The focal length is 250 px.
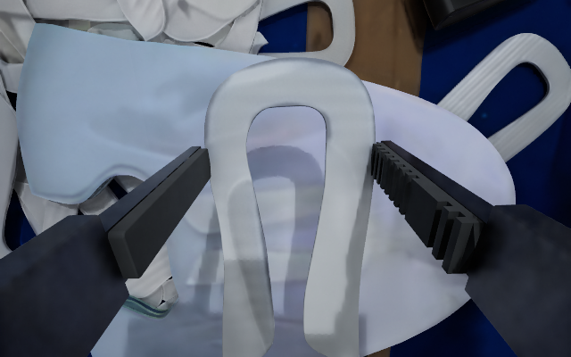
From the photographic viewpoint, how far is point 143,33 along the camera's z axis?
5.95 inches

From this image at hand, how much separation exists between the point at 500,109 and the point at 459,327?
0.168 m

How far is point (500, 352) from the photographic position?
20.3 cm

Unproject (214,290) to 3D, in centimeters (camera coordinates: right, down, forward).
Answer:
(-5.0, 7.9, 17.9)

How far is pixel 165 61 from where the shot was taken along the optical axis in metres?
0.149

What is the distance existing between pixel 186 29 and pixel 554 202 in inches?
10.98

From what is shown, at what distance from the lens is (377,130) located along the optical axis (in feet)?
0.512

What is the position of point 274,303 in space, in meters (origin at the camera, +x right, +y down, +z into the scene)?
(-0.008, 0.088, 0.179)

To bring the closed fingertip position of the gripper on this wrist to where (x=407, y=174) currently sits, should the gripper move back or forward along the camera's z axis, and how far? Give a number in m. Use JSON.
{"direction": "back", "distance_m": 0.032}

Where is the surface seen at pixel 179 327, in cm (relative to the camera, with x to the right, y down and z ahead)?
(-7.8, 11.0, 18.6)

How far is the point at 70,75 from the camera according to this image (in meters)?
0.149

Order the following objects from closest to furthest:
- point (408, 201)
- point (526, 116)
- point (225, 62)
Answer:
point (408, 201) → point (225, 62) → point (526, 116)

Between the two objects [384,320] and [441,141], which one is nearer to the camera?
[441,141]

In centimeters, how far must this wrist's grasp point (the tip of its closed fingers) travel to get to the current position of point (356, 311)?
7.0

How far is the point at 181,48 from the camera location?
0.483 ft

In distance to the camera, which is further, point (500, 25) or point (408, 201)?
point (500, 25)

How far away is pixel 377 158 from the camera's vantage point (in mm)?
89

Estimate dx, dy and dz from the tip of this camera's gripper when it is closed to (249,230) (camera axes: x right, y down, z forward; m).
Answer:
(-0.016, 0.028, 0.003)

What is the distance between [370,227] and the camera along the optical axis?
168 millimetres

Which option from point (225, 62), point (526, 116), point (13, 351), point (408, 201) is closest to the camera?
point (13, 351)

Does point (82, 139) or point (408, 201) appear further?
point (82, 139)

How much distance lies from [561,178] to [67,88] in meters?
0.333

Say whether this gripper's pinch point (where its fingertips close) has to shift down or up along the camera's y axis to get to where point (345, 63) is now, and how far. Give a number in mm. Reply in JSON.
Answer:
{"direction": "up", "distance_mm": 68}

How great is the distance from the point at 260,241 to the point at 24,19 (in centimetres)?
19.6

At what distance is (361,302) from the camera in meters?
0.180

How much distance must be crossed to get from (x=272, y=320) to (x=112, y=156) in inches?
5.42

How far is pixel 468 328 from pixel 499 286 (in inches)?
8.57
